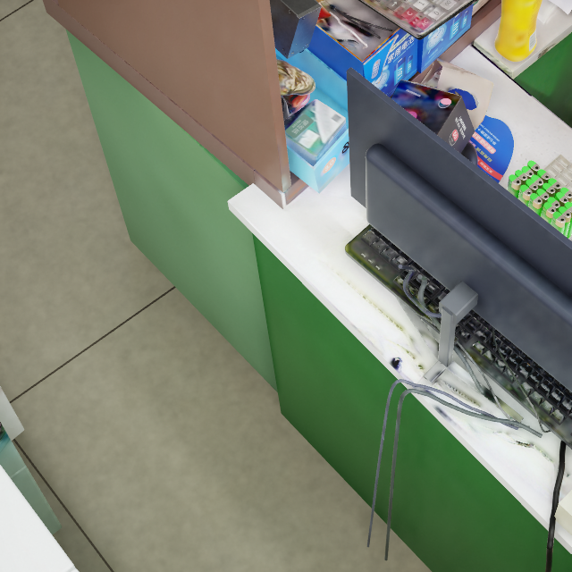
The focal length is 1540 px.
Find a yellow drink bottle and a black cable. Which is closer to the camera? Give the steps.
Yellow drink bottle: pixel (525, 15), depth ≈ 226.2 cm
Black cable: pixel (552, 517), depth ≈ 201.6 cm
Comparison: 201.6 < 226.2
Closer to the camera: black cable
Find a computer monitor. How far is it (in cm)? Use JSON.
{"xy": [399, 177], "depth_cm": 193.7}
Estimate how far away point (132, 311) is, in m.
3.105
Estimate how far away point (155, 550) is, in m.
2.873
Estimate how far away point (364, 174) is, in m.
2.071
